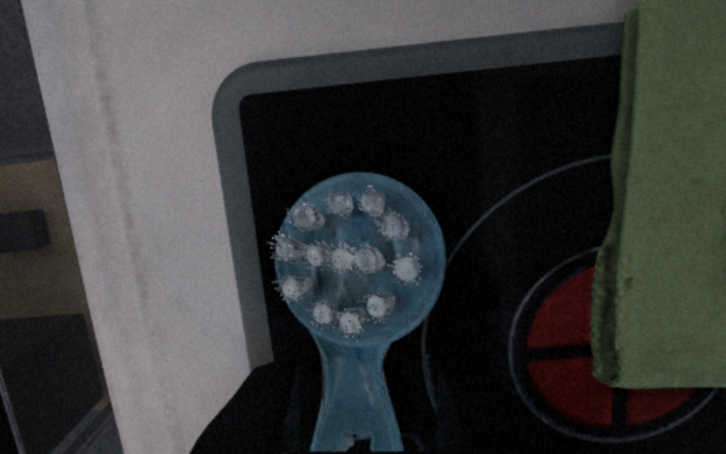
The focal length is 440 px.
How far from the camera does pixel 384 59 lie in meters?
0.106

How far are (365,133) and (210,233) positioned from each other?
0.168 feet

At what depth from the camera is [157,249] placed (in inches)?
4.86

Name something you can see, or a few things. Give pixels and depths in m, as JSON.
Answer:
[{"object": "light blue brush", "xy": [377, 254], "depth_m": 0.090}]

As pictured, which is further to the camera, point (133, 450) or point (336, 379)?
point (133, 450)

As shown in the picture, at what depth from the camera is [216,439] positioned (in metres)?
0.079

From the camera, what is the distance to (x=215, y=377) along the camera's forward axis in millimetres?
133

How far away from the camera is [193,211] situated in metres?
0.121

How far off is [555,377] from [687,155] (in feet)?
0.218

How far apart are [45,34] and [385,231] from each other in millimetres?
102

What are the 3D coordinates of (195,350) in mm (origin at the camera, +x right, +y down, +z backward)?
(-50, 36, -131)

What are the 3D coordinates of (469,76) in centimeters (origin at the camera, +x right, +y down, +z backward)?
(2.6, -3.7, -10.7)

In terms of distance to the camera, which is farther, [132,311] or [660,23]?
[132,311]

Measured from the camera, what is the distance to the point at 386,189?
0.103m

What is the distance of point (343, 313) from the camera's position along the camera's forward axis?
9.0 cm

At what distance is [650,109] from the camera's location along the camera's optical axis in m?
0.101

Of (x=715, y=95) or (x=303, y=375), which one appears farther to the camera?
(x=303, y=375)
